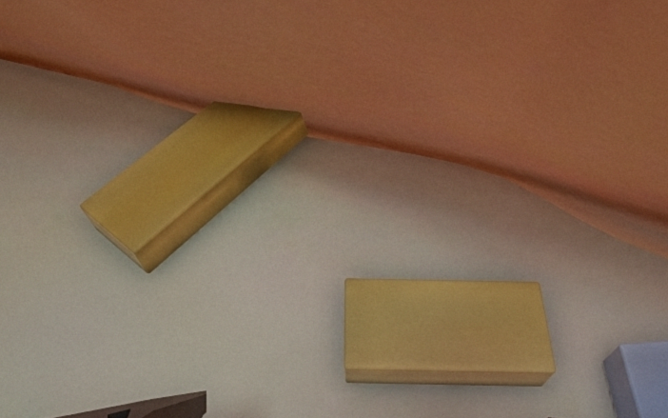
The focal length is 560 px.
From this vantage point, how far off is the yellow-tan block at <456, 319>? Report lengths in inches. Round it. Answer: 6 in
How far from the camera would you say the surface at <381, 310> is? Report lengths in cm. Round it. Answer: 16 cm
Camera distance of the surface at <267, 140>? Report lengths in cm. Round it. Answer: 19 cm
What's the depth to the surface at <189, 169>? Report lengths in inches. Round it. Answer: 7 in
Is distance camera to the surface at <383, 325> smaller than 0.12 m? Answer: no
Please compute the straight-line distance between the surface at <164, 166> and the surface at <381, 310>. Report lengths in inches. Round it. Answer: 3 in
